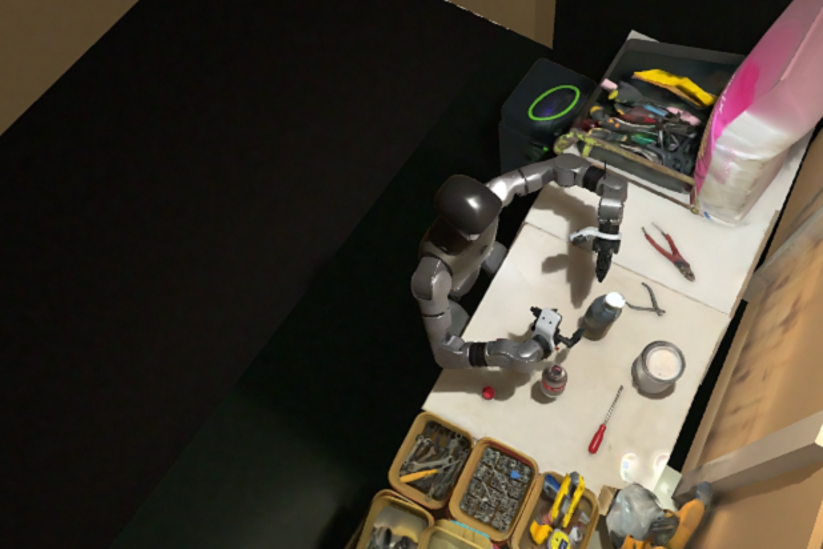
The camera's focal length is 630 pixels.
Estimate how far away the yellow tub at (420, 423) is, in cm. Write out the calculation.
Physical size ≈ 20.5 cm
Edge pixels: (411, 499), (450, 422)
Size in pixels = √((450 − 411)² + (499 − 422)²) = 86 px
Depth = focal length × physical size / size in pixels = 630 × 20.5 / 86 = 150.2 cm
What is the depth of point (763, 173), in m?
1.579
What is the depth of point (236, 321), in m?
2.597
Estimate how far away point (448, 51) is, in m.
3.040
